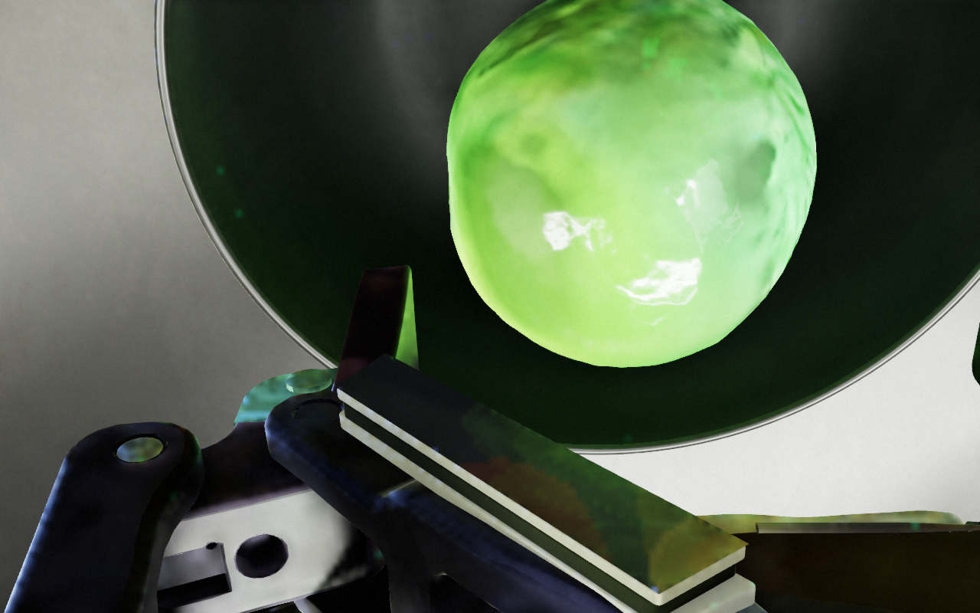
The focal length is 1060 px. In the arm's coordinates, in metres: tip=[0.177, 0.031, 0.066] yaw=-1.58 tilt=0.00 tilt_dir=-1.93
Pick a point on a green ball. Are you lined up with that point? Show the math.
Green ball: at (618, 165)
Going straight down, the gripper lands at: (660, 228)
Gap right in the image ≈ -0.008 m
Gap up in the image ≈ 0.012 m
Image right, in the arm's axes = (cos(yaw), sin(yaw)) = (cos(-1.58), sin(-1.58)) = (-0.009, -1.000)
Image up, in the arm's axes = (-sin(yaw), cos(yaw)) = (1.000, -0.009)
Move = gap right × image right + gap up × image up = -0.008 × (-0.009, -1.000) + 0.012 × (1.000, -0.009) = (0.012, 0.008) m
Goal = tip + move = (0.177, 0.031) + (0.012, 0.008) = (0.189, 0.039) m
Distance to move = √(0.012² + 0.008²) = 0.014 m
Lined up (within 0.02 m)? 0.014 < 0.02, so yes
